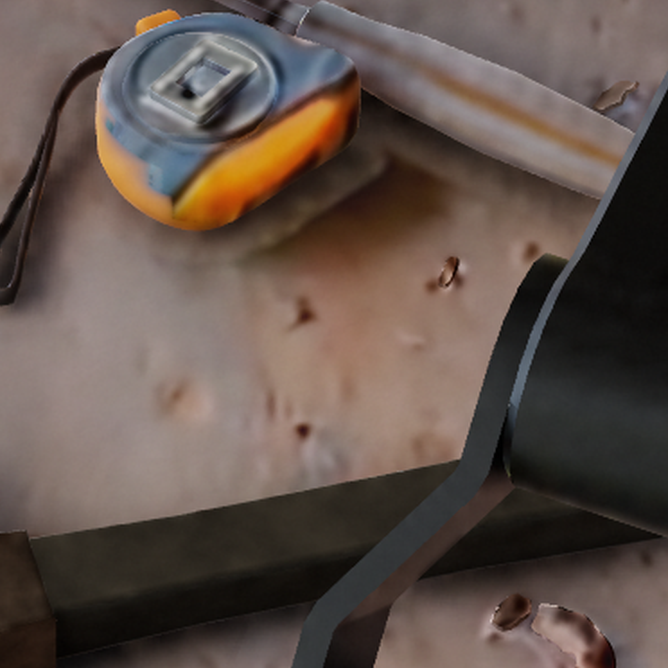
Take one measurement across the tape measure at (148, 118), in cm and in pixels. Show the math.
True size ≈ 5.3 cm
Opposite edges: (122, 47), (189, 229)
Apparent size = √((189 − 122)² + (229 − 47)²) = 194 px
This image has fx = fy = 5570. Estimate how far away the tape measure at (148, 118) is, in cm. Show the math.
Depth = focal length × true size / apparent size = 5570 × 5.3 / 194 = 152.2 cm
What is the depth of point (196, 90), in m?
1.496
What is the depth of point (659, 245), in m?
0.886
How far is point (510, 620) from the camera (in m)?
1.419
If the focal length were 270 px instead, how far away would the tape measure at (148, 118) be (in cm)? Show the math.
Depth = focal length × true size / apparent size = 270 × 5.3 / 194 = 7.4 cm
